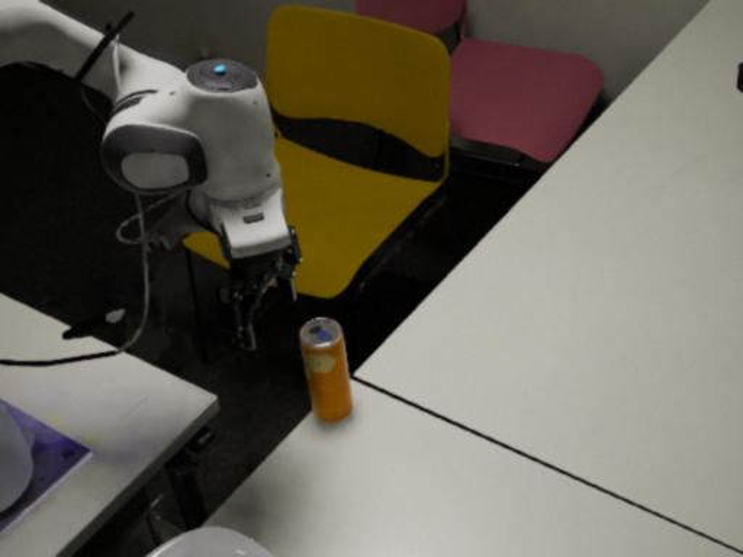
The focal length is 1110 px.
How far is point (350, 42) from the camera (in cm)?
244.3
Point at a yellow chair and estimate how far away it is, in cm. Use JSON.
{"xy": [333, 234], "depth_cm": 234.0}
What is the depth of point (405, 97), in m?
2.407
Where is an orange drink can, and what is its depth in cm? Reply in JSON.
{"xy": [327, 356], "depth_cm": 144.8}
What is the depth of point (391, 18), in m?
2.661
